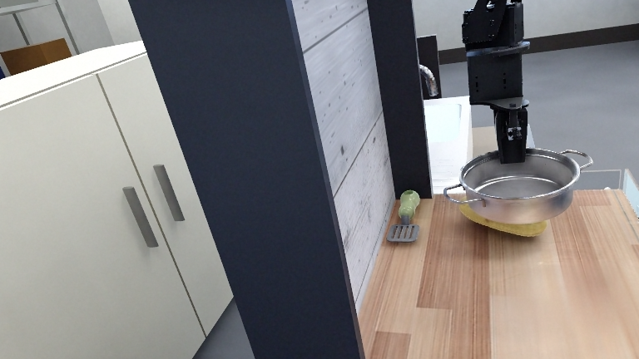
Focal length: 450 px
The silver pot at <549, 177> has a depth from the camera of 17.0 in.
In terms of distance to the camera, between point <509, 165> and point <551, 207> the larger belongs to point <509, 165>.
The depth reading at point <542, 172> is 17.2 in.
